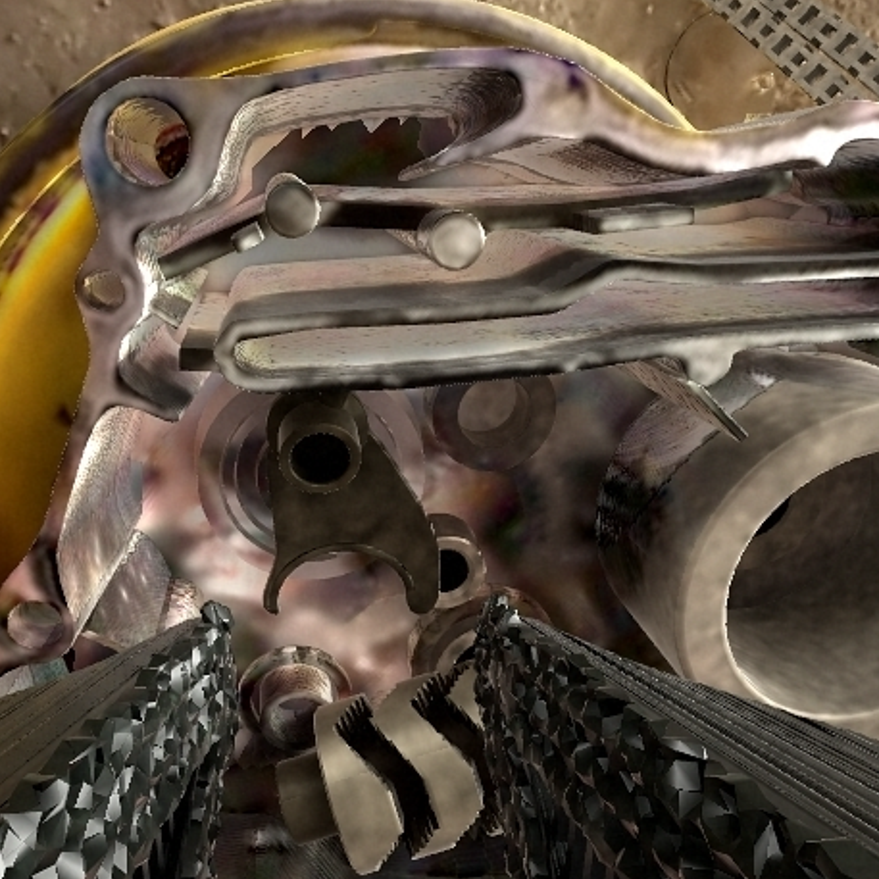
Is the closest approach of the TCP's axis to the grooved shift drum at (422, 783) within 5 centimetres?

no

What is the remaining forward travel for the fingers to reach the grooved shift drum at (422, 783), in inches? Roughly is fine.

2 inches

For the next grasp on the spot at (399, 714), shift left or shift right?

right

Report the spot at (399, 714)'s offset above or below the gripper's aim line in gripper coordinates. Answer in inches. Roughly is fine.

down by 2 inches

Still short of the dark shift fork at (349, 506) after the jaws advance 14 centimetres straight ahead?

no

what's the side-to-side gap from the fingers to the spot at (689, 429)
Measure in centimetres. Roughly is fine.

right by 7 centimetres

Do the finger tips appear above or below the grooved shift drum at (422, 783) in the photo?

above

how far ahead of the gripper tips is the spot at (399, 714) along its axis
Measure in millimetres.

52 millimetres

